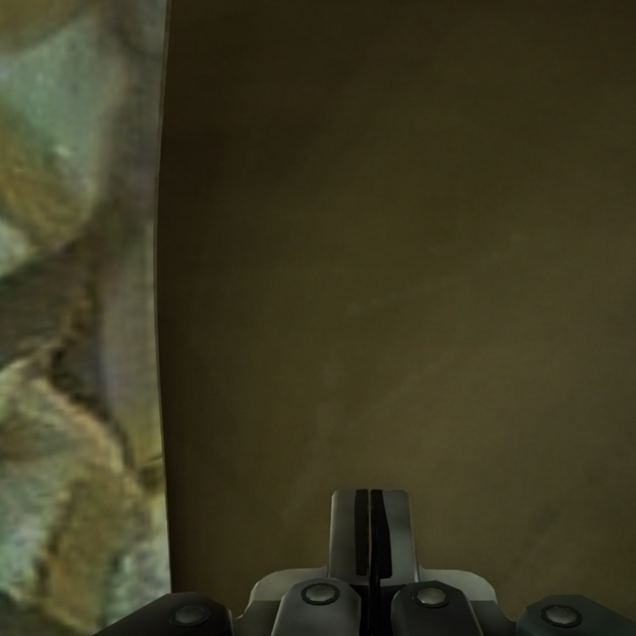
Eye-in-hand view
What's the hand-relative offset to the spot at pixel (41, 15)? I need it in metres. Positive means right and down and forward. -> -0.080, -0.107, +0.066
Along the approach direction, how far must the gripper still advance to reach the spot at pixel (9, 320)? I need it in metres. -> 0.036
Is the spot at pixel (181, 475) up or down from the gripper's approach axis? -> down
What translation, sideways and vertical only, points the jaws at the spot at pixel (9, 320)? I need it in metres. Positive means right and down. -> -0.083, -0.037
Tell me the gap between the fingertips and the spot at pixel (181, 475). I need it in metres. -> 0.084
